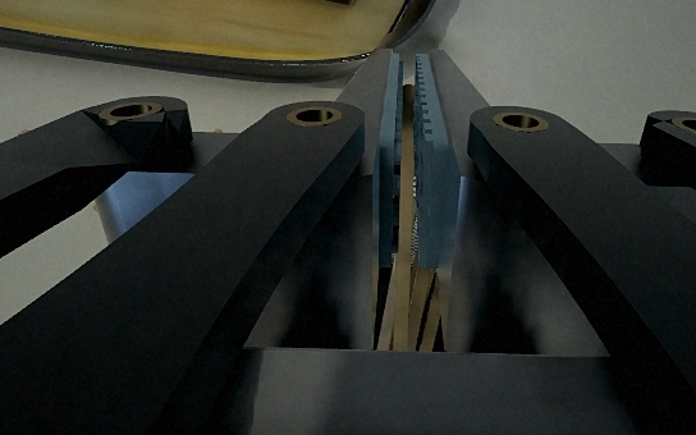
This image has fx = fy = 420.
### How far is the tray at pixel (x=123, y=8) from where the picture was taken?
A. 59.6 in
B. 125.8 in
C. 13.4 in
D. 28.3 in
C.

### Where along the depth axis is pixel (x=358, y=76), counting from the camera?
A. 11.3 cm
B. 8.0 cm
B.

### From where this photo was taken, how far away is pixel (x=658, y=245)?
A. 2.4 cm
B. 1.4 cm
A.

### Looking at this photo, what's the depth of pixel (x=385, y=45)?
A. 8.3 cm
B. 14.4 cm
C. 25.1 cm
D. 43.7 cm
C.

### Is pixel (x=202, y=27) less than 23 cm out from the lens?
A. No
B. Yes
A.

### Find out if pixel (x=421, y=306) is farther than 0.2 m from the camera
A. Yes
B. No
B.

